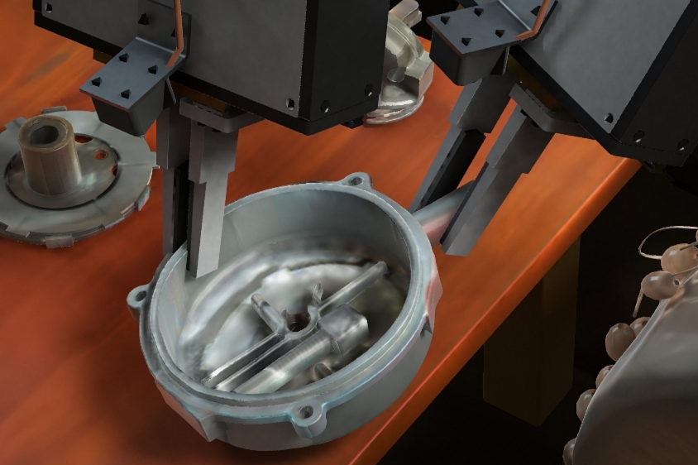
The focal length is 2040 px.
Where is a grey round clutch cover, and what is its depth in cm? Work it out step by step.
Location: (289, 353)
Edge pixels: (139, 343), (442, 290)
Apparent span = sqrt((442 - 139)**2 + (343 - 290)**2) = 308 px
Real span ~ 12.7 cm
Depth = focal length * real span / apparent span = 2040 * 12.7 / 308 = 84.1 cm
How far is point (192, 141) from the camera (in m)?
0.83
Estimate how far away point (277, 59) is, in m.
0.78
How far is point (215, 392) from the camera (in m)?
0.81
